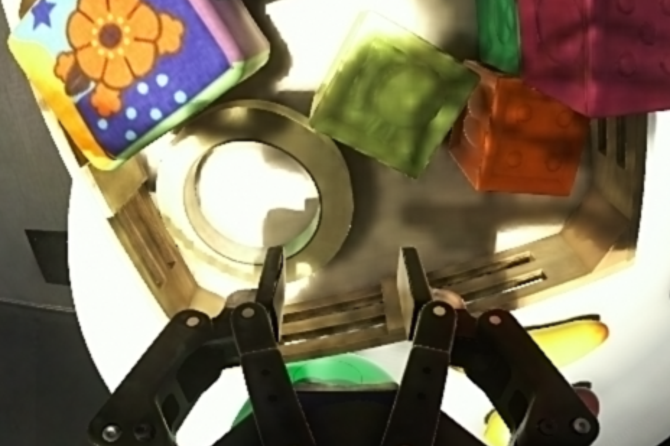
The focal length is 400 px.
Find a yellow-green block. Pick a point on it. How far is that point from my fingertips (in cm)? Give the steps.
Where the fingertips would meet: pixel (340, 260), depth: about 17.4 cm
Yellow-green block: pixel (371, 104), depth: about 16.3 cm
Ahead = object depth - fingertip depth = 16.3 - 17.4 = -1.1 cm
Right of the fingertips: about 1.2 cm
Down from the fingertips: about -6.6 cm
Total distance = sqrt(ahead^2 + right^2 + down^2) = sqrt((-1.1)^2 + 1.2^2 + (-6.6)^2) = 6.8 cm
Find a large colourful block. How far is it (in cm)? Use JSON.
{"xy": [123, 77], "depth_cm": 12.9}
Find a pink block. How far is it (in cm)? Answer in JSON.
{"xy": [649, 55], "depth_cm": 9.8}
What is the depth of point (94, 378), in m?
0.977
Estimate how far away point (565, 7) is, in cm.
10.6
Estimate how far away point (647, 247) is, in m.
0.262
